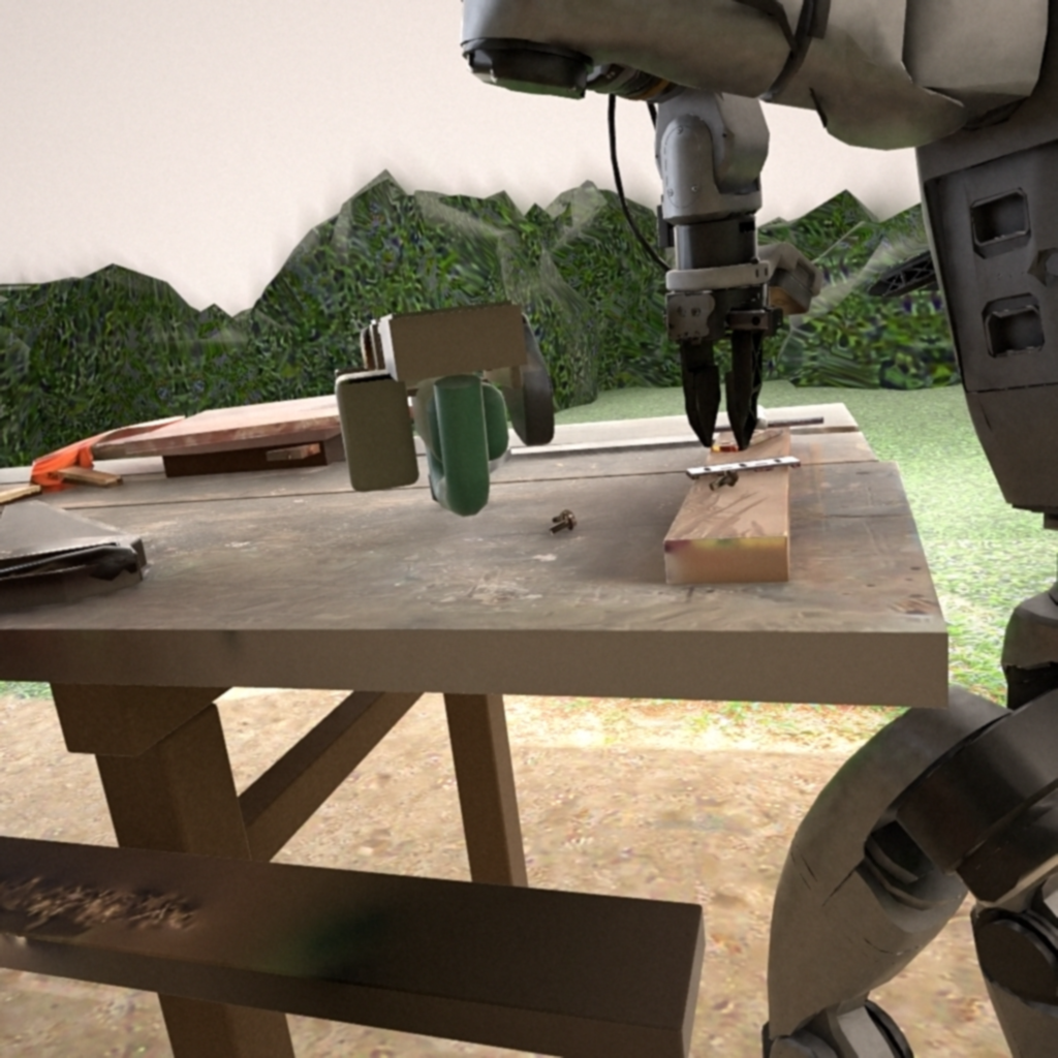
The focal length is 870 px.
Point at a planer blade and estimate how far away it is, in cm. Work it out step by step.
Position in the image: (739, 466)
Edge pixels: (686, 474), (798, 460)
Size in the image = √((798 - 686)² + (474 - 460)²) = 113 px
True size ≈ 7.8 cm
Distance = focal length · true size / size in the image = 870 · 7.8 / 113 = 60.1 cm
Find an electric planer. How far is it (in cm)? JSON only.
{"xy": [448, 390], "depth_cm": 53.2}
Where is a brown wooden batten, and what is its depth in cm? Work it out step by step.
Position in the image: (743, 514)
Edge pixels: (671, 524), (789, 524)
Size in the image = 789 - 671 = 118 px
True size ≈ 6.5 cm
Distance = focal length · true size / size in the image = 870 · 6.5 / 118 = 47.9 cm
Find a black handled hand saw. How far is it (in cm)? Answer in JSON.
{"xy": [72, 566], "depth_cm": 58.4}
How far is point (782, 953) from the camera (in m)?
0.653
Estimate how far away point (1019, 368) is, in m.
0.468
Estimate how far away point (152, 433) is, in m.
1.054
